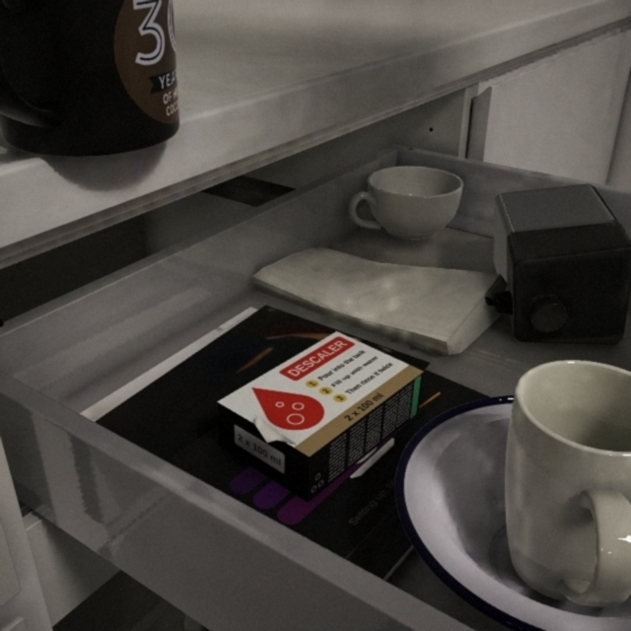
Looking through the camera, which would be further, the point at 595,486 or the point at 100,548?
the point at 100,548

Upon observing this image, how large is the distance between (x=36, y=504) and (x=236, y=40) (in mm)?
425

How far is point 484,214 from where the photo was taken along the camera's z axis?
0.753m

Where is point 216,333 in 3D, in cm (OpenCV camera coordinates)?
(-7.9, 1.5, 57.1)

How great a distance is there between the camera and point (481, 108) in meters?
0.761

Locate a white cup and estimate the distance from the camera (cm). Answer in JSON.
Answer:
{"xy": [388, 194], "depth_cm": 70.2}

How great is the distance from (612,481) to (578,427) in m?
0.070

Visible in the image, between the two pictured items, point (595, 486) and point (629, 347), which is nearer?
point (595, 486)

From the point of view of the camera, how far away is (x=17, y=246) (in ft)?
1.165

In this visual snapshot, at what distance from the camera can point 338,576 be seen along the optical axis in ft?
0.924

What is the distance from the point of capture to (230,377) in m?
0.509

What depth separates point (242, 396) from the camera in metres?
0.425

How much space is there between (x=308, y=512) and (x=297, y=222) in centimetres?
33.9

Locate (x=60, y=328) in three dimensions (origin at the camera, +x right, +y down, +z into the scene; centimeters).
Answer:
(-17.0, 0.9, 47.5)

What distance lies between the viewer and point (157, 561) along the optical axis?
36.1 cm

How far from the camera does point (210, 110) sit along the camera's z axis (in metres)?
0.415

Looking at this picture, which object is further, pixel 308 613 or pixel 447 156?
pixel 447 156

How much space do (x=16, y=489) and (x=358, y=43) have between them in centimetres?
44.9
